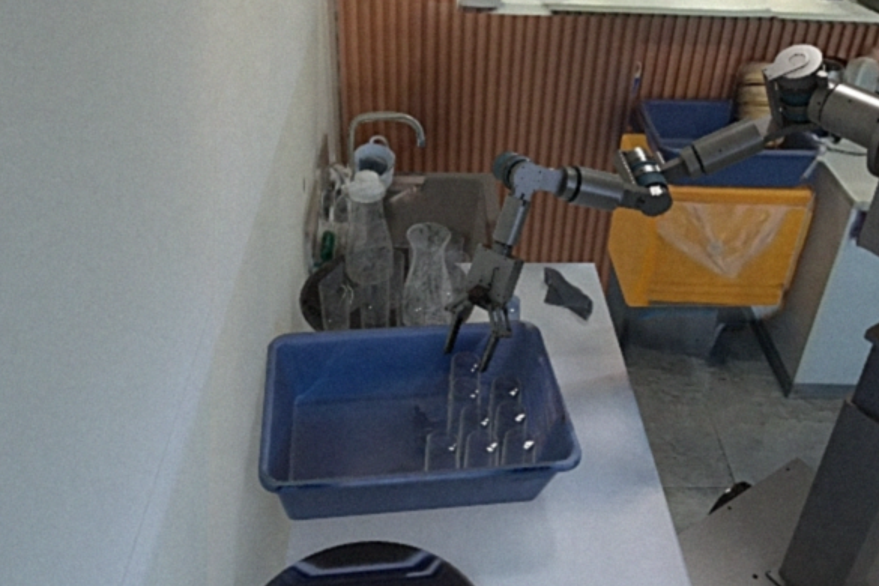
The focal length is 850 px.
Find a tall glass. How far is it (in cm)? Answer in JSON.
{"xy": [377, 302], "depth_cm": 175.9}
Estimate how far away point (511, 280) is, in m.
1.52
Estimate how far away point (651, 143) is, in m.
2.74
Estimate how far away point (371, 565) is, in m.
1.33
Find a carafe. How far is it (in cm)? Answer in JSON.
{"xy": [362, 230], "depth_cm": 186.8}
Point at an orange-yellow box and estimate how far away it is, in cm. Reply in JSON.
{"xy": [720, 247], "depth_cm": 274.5}
